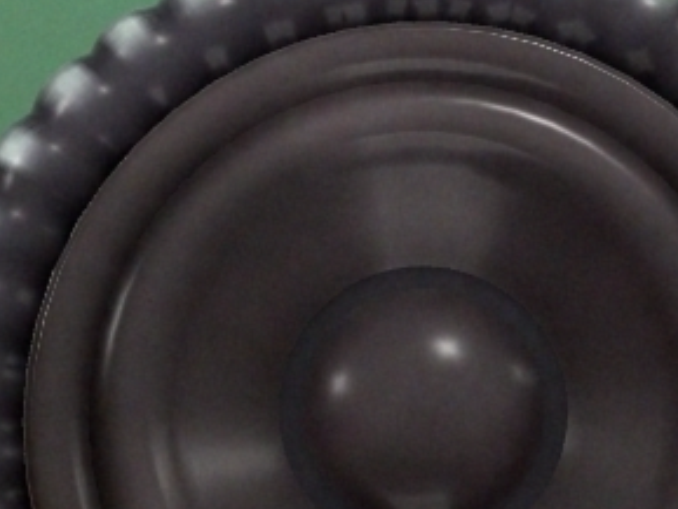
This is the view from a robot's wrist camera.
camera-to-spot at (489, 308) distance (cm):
7
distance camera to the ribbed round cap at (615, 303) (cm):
7
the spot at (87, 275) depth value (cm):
7
